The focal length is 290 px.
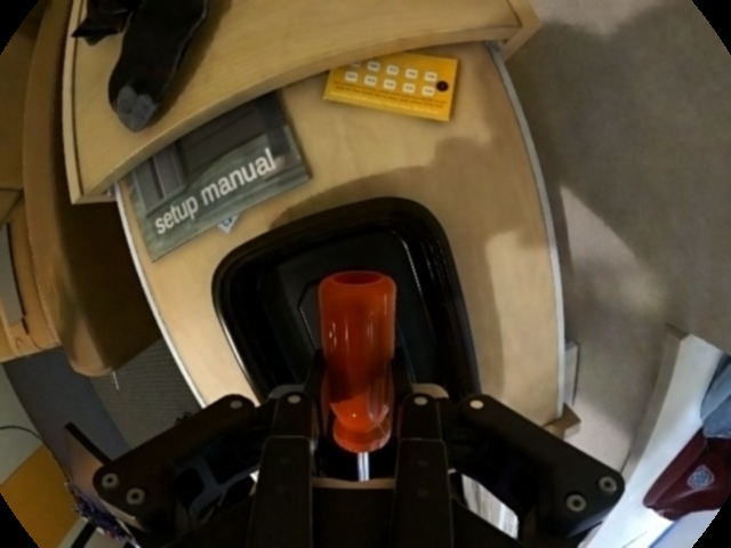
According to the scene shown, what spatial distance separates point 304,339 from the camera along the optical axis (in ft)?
0.714

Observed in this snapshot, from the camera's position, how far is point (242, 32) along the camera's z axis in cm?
13.4

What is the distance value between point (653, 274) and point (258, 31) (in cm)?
36.9

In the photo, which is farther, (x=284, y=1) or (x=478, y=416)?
(x=284, y=1)

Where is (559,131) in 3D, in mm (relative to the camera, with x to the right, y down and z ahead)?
(227, -167, 264)

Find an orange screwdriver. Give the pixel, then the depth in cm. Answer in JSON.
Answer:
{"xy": [364, 373], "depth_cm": 11.0}

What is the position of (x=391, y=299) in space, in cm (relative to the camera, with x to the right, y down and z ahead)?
(1.0, 1.0, 11.0)

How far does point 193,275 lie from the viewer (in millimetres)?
209

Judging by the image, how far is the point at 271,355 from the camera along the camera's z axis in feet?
0.663

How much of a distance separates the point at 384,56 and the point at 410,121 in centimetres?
5.5

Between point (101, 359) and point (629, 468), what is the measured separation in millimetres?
627

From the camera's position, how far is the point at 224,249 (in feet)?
0.670

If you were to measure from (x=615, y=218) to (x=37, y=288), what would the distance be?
4.333 ft

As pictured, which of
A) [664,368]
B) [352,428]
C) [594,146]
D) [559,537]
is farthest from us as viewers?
[594,146]

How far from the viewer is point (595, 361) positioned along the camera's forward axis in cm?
28.7

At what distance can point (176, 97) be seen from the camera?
14.3 cm

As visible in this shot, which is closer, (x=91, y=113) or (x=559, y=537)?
(x=559, y=537)

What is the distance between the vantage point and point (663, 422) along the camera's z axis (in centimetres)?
15.6
